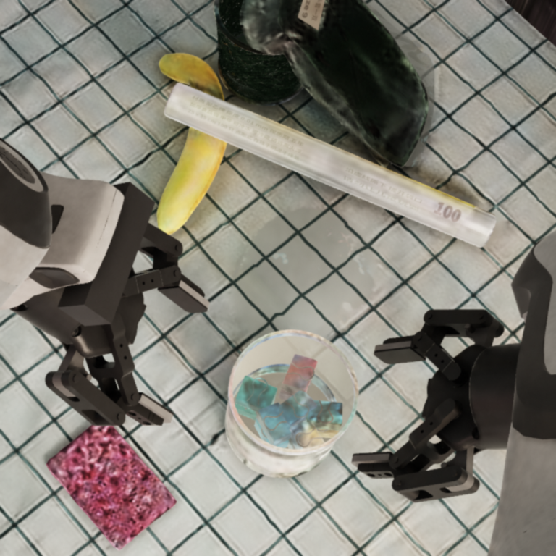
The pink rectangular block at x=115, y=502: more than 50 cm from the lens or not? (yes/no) Yes.
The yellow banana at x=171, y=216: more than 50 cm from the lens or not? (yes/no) Yes.
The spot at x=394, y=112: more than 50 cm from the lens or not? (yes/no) Yes.
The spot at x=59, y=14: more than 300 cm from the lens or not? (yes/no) No.
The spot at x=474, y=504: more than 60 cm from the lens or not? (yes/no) Yes.
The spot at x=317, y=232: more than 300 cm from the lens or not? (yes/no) No.
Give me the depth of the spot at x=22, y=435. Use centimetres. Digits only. 100.9
